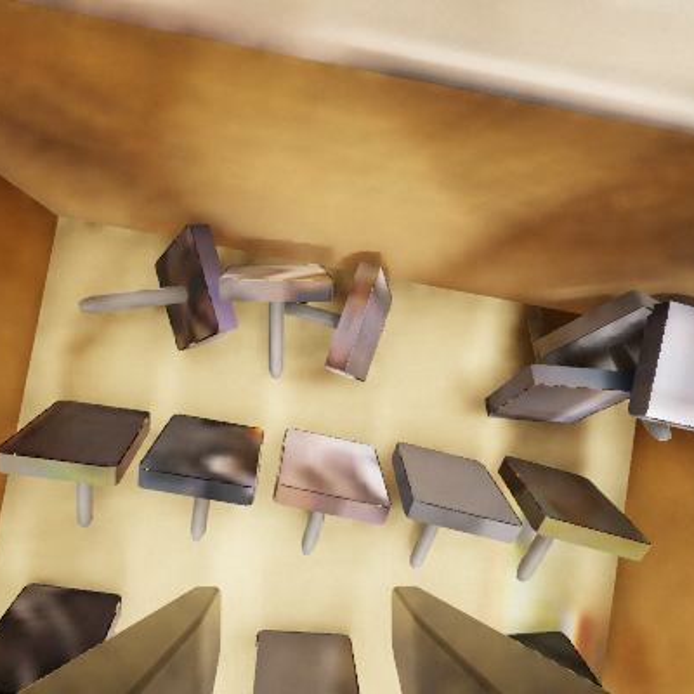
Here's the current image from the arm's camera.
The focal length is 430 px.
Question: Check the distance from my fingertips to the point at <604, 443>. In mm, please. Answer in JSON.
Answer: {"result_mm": 68}

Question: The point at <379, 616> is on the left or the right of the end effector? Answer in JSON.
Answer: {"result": "right"}

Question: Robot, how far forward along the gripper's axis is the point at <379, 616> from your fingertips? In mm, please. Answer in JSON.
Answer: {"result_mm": 13}

